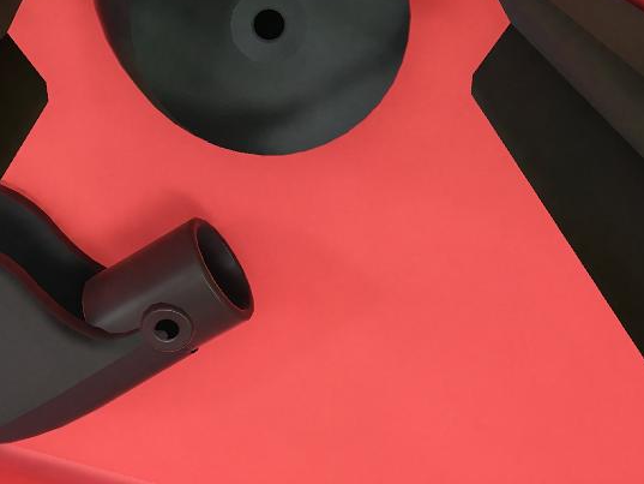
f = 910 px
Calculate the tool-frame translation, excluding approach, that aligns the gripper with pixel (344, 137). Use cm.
You'd move 1.6 cm right and 2.8 cm down.
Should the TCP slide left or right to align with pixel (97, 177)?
Easy: left.
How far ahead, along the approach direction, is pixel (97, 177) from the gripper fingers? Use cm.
Approximately 2.5 cm.
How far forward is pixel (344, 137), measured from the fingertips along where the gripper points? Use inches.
Roughly 1.0 in.
